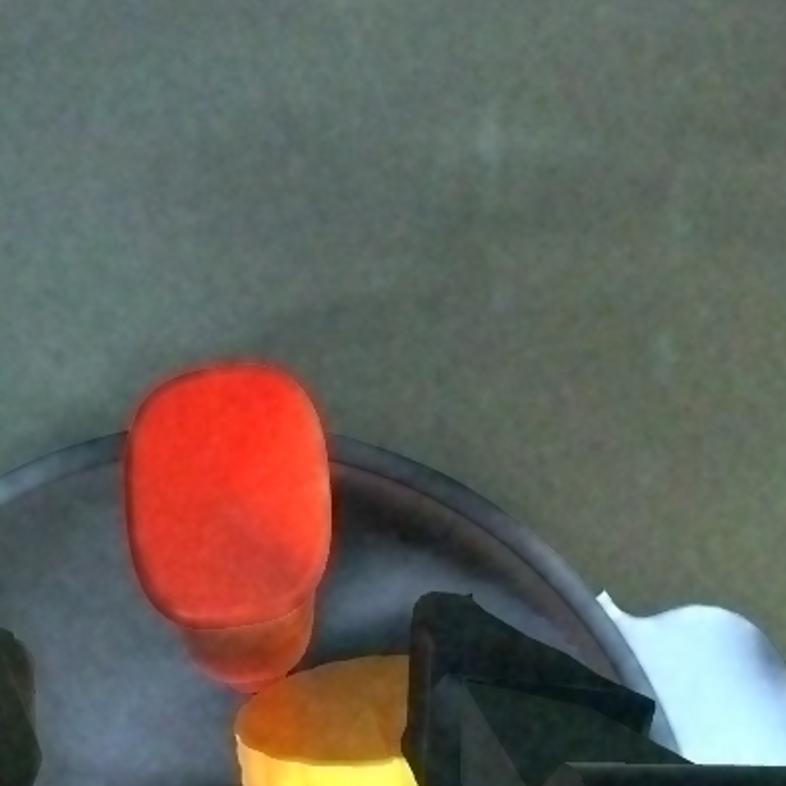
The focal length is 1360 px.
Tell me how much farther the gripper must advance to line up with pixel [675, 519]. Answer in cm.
7.4 centimeters along the approach axis.
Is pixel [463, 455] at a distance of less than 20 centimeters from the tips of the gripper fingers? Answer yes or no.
yes
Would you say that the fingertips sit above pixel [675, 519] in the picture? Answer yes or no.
No.
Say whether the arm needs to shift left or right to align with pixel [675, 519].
Confirmed: right.
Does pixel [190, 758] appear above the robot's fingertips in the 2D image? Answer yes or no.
No.
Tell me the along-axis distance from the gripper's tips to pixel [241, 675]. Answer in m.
Something like 0.026 meters.
